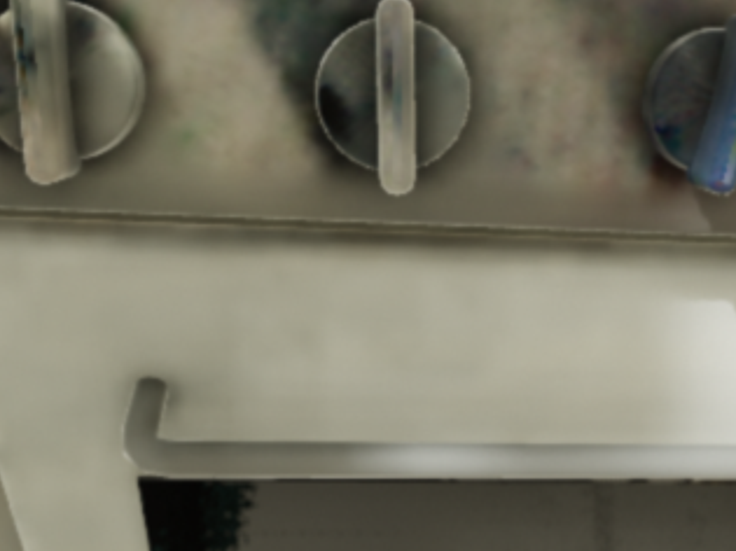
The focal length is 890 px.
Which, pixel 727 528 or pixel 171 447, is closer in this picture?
pixel 171 447

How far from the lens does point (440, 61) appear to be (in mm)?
224

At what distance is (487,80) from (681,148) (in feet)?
0.18

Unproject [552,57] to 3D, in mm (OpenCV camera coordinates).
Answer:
(50, -59, 235)

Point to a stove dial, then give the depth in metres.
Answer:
(706, 85), 0.228 metres

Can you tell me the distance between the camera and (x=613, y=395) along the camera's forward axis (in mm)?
332

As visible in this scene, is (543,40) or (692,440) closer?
(543,40)

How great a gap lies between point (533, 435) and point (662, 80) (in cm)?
16.5

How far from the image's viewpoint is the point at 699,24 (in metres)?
0.23

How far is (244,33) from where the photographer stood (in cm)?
23.2

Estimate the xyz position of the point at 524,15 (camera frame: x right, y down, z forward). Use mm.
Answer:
(42, -69, 232)

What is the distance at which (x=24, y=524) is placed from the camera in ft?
1.24

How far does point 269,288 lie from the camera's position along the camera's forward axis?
29.6cm

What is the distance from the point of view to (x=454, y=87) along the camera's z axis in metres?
0.23

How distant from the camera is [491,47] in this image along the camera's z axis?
0.767 ft

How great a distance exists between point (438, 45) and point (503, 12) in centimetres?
2.3

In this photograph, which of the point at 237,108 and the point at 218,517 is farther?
the point at 218,517

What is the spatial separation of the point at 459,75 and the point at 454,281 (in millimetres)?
88
